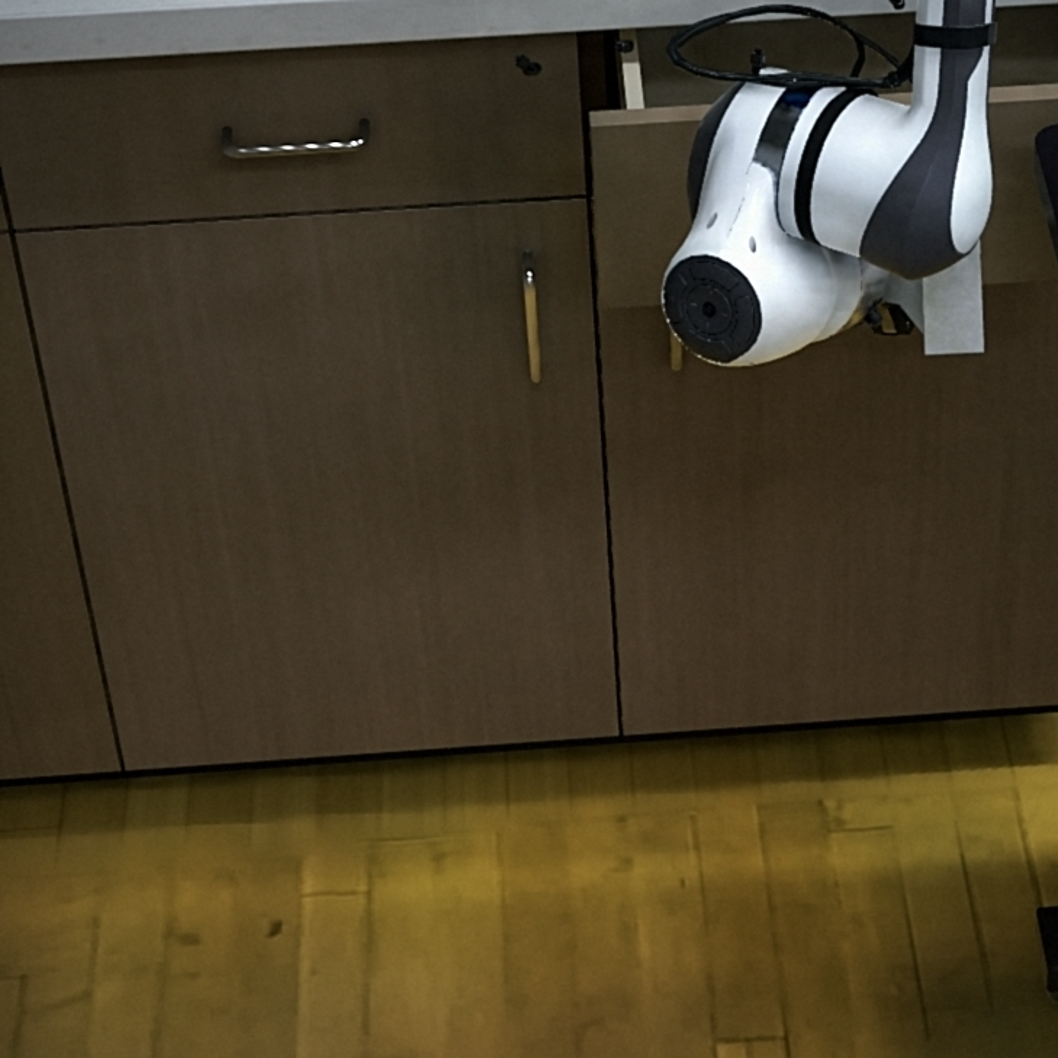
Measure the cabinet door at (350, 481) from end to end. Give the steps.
True size: about 43.1 cm
Opposite edges: (69, 499), (602, 466)
Size in the image = sqrt((602 - 69)^2 + (499 - 466)^2) = 534 px
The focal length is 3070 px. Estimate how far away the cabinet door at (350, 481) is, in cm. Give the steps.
Depth = focal length * true size / size in the image = 3070 * 43.1 / 534 = 247.8 cm
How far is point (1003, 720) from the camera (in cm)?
283.2
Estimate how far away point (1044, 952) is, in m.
2.483
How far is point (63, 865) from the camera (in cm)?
271.2
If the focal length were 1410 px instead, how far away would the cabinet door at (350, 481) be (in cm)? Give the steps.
Depth = focal length * true size / size in the image = 1410 * 43.1 / 534 = 113.8 cm
